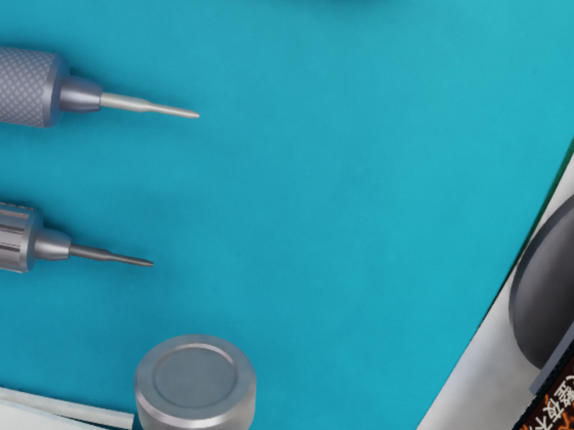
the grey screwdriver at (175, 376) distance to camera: 0.08 meters
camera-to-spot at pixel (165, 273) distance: 0.15 meters
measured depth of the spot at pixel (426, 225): 0.14 meters
